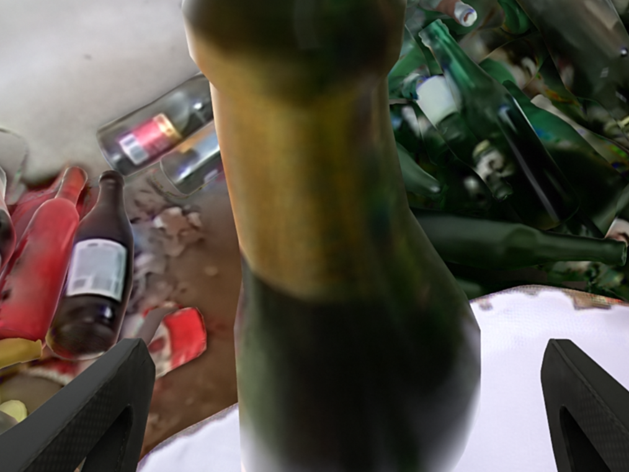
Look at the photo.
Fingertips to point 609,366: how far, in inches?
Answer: 9.0 inches away.
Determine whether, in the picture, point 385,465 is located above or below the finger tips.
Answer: Point 385,465 appears below the finger tips in the picture.
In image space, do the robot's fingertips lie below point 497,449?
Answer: No.
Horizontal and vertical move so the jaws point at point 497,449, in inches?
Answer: 2.7 inches to the right and 6.0 inches down should do it.
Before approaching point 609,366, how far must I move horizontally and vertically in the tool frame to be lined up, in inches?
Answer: To line the gripper up with point 609,366 in its own frame, it should move 5.4 inches to the right and 5.5 inches down.
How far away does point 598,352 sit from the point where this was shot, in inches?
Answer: It's about 12.6 inches away.
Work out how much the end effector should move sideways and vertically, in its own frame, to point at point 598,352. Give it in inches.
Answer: In the tool frame, pointing the fingers straight at point 598,352 calls for a shift of 5.2 inches to the right and 5.4 inches down.
